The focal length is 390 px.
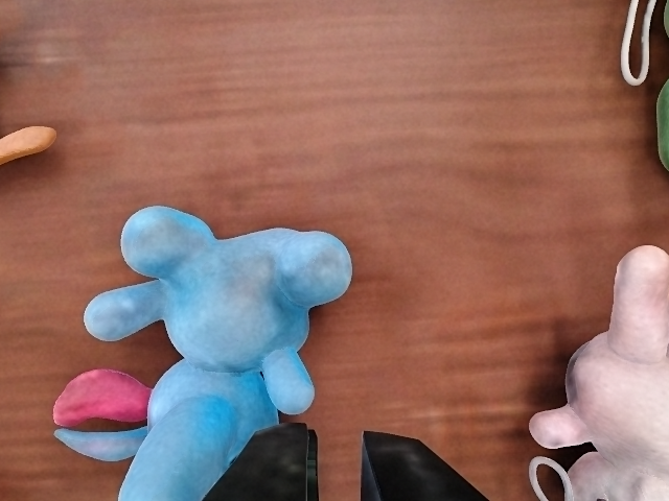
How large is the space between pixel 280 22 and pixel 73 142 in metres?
0.08

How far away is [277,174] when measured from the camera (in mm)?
124

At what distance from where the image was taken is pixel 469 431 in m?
0.13

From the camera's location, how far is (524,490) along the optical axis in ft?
0.42

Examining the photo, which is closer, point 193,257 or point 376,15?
point 193,257

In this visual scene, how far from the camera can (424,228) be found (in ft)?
0.42

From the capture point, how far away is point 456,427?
12.7cm

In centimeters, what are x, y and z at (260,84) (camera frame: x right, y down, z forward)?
(-2.4, -5.4, 12.4)

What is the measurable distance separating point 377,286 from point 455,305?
0.084ft

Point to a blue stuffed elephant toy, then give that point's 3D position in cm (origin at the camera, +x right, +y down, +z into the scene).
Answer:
(246, 334), at (-2.1, 2.0, 9.1)

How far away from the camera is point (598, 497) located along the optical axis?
109 mm

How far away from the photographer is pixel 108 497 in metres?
0.12

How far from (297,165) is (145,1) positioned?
0.236 feet

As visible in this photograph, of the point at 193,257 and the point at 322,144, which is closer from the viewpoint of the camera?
the point at 193,257

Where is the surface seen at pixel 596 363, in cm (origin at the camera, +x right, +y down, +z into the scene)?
(7.0, 3.0, 10.8)

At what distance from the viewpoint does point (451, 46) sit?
129 mm

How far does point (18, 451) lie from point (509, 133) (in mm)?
186

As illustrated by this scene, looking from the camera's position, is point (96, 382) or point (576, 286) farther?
point (576, 286)
